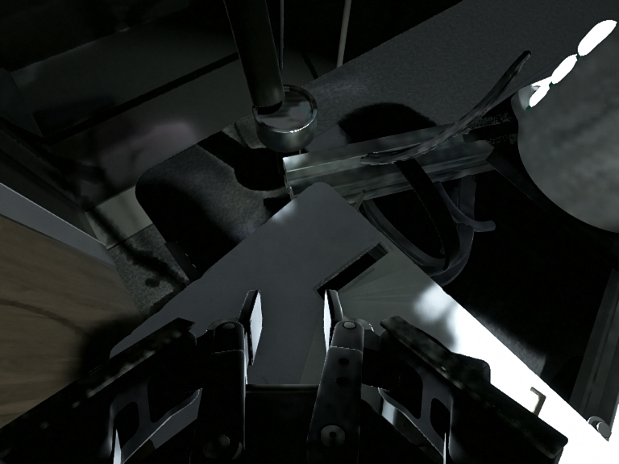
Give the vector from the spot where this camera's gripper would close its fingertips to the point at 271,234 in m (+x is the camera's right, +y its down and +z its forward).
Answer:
(-0.020, -0.039, 0.057)

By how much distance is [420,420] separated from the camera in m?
0.105

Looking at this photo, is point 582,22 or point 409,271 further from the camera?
point 582,22

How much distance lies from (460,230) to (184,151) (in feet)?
1.002

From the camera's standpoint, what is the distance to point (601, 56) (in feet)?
0.693

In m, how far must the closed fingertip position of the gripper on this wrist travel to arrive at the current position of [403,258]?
0.094

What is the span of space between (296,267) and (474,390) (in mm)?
147

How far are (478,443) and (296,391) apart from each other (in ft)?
0.163

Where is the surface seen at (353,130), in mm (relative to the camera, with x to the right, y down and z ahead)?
(53, -124, 370)

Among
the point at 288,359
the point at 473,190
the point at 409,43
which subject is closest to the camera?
the point at 288,359

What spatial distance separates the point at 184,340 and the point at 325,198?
0.152 metres

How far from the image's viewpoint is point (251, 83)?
0.242 metres

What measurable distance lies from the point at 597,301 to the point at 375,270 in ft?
0.685

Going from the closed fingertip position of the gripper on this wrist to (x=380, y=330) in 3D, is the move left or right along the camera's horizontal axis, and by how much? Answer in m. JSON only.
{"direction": "right", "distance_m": 0.057}

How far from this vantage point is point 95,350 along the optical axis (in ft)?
2.405

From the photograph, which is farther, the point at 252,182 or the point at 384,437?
the point at 252,182

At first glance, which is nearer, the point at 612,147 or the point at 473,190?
the point at 612,147

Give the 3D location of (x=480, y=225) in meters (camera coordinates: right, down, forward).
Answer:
(0.157, -0.006, 0.278)

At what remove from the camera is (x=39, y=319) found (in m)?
0.621

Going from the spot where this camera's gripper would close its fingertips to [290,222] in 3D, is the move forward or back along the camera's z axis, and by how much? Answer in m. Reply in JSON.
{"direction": "forward", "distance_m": 0.060}

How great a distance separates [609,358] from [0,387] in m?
0.737

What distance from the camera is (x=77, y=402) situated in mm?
80

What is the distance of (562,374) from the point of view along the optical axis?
256 millimetres

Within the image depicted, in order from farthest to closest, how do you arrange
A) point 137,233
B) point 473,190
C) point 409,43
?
point 137,233 → point 409,43 → point 473,190

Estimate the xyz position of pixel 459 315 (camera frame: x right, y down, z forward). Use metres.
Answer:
(0.102, 0.057, 0.206)

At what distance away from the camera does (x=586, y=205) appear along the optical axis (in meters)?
0.235

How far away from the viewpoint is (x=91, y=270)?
991 mm
